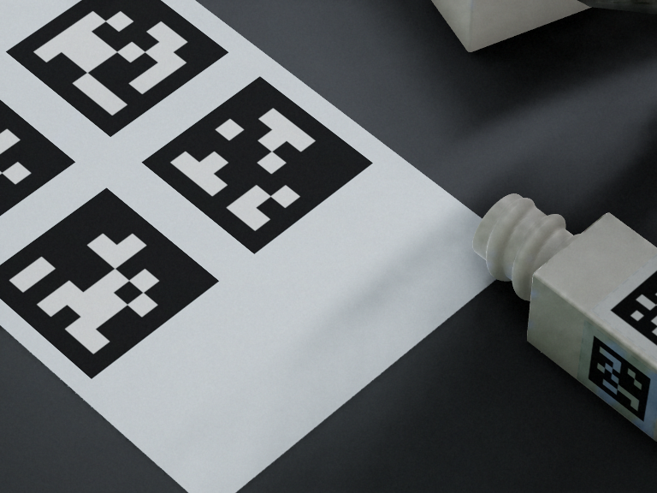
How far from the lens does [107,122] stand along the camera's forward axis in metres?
0.73

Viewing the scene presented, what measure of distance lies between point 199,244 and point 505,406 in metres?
0.10

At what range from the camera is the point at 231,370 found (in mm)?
677

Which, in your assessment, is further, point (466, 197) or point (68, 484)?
point (466, 197)

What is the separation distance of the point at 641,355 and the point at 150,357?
132mm

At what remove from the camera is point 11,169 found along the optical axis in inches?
28.37

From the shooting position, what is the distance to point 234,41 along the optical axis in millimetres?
751

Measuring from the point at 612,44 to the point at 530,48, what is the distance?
24 millimetres

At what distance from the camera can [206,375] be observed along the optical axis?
0.68 metres

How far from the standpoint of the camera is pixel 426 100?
0.74 metres

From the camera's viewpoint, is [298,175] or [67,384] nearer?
[67,384]

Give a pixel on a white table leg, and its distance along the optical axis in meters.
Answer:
(607, 350), 0.653 meters

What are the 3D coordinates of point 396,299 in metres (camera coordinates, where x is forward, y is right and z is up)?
(0.692, 0.019, -0.014)

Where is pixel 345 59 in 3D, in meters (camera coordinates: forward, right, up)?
(0.747, 0.005, 0.055)

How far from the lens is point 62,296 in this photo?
2.273 feet

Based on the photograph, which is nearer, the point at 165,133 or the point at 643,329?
the point at 643,329

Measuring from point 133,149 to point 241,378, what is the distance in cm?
8.7

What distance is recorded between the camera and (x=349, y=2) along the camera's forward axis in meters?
0.76
